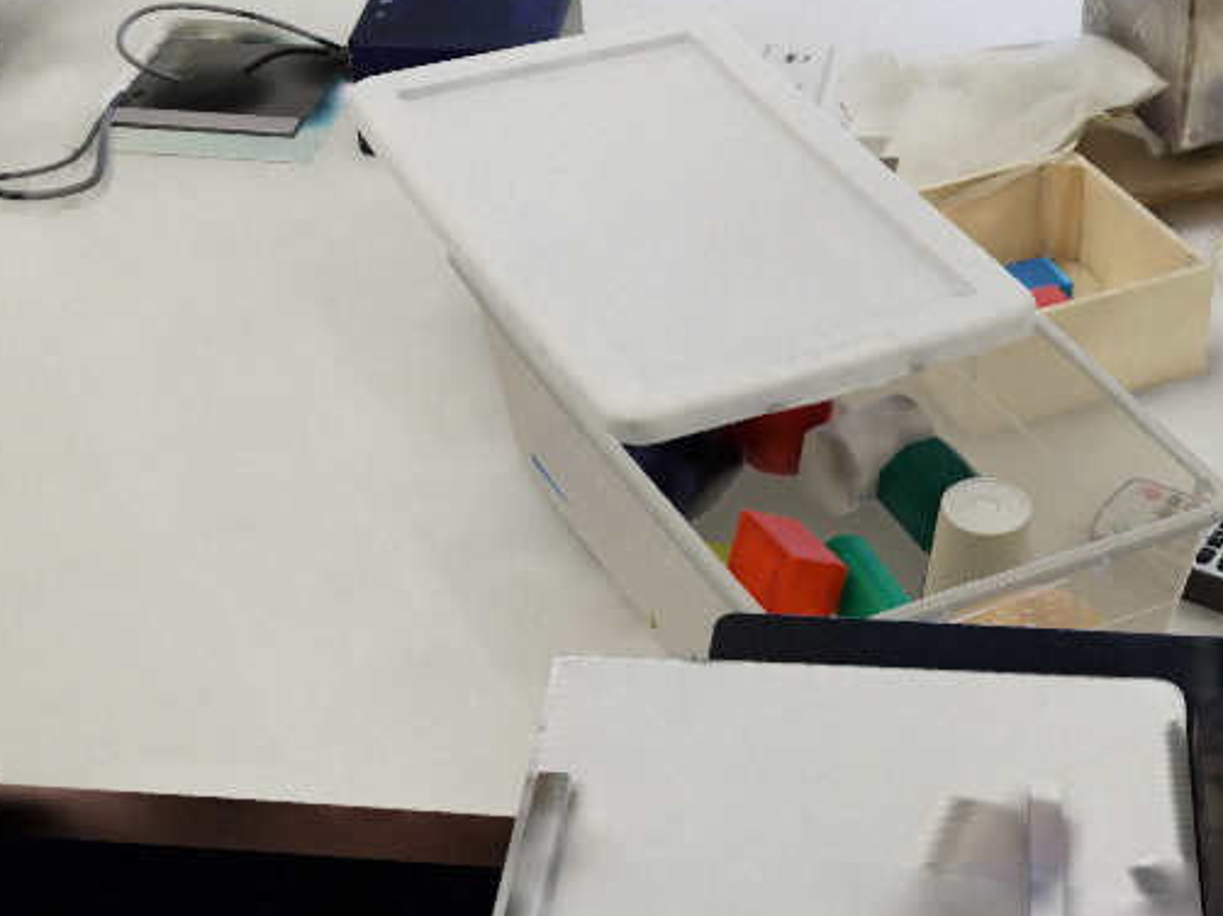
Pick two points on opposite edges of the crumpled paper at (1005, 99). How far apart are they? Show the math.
Physical size ≈ 13.5 cm
Edge pixels: (894, 155), (1117, 44)
Apparent size = √((1117 - 894)² + (155 - 44)²) = 249 px
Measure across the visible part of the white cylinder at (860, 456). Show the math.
Physical size ≈ 6.4 cm
Edge pixels: (801, 483), (930, 425)
Apparent size = √((930 - 801)² + (483 - 425)²) = 141 px
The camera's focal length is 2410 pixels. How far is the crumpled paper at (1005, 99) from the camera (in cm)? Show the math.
Depth = focal length × physical size / apparent size = 2410 × 13.5 / 249 = 130.7 cm
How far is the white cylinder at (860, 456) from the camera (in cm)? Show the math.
Depth = focal length × physical size / apparent size = 2410 × 6.4 / 141 = 109.4 cm
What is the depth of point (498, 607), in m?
1.037
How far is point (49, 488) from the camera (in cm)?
110.9
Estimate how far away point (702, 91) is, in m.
1.197
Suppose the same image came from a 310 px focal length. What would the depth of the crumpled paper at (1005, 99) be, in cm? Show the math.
Depth = focal length × physical size / apparent size = 310 × 13.5 / 249 = 16.8 cm
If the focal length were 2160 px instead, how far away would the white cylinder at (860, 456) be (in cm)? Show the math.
Depth = focal length × physical size / apparent size = 2160 × 6.4 / 141 = 98.0 cm
